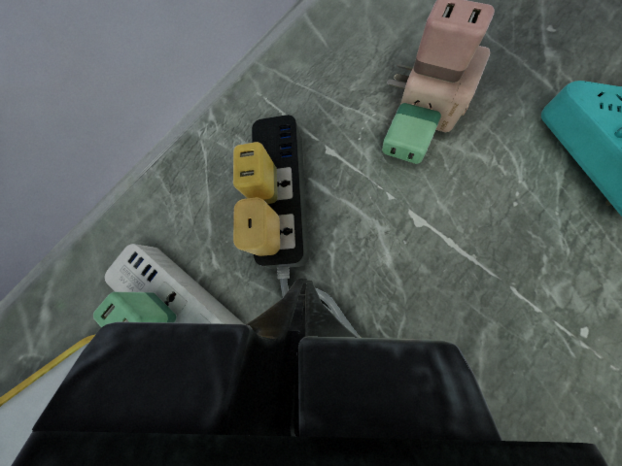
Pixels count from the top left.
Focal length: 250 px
Q: How far apart are the black power strip at 293,233 and the pink cube socket at 428,90 in real space, point to point? Report lengths in millimetres. Leave out the unit.
A: 177
Q: Which is farther from the spot the photo was taken from, the pink plug at 443,24 or the green plug at 411,142?
A: green plug
Q: Camera distance of the black power strip at 293,233? Report lengths in millimetres. Leave out the unit.
A: 236
Q: please estimate depth for the pink cube socket at 428,90
Report lengths in millimetres. Leave out the unit.
A: 223
